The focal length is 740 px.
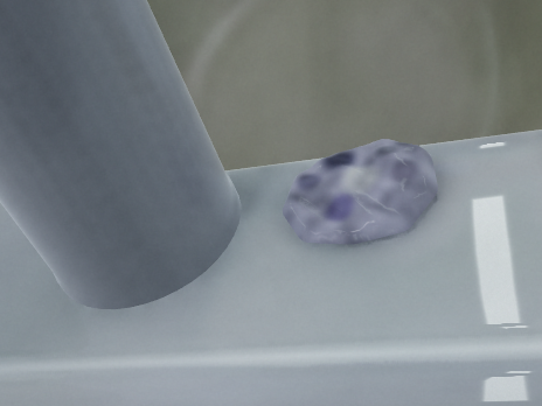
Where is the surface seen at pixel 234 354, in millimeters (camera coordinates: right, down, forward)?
(-8, 31, 155)

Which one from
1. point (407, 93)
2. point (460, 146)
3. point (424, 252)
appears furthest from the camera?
point (407, 93)

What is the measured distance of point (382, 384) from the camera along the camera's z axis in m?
0.12

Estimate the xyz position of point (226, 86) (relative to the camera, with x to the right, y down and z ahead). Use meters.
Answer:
(-0.029, -0.074, 0.467)

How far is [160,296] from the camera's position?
0.594 ft

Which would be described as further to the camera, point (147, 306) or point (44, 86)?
point (147, 306)

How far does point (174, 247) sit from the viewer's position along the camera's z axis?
17.6 cm

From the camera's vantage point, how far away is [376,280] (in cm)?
16.5

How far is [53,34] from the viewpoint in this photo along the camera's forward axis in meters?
0.14

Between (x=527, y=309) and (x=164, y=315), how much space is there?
82 millimetres

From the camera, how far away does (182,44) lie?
0.48m

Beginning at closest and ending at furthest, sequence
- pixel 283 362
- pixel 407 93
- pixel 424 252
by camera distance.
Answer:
1. pixel 283 362
2. pixel 424 252
3. pixel 407 93

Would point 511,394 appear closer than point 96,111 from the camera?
Yes

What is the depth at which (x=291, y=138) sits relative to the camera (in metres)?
0.43

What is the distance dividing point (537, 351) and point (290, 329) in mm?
56

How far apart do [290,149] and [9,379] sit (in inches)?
11.79

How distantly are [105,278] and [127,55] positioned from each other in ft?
0.18

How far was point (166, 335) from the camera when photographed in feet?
0.56

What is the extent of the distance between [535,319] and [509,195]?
0.122 feet

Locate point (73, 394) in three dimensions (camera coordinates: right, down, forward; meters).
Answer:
(-0.037, 0.036, 0.138)

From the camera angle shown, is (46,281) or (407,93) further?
(407,93)

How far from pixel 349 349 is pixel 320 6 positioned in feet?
1.12

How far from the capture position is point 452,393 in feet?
0.38
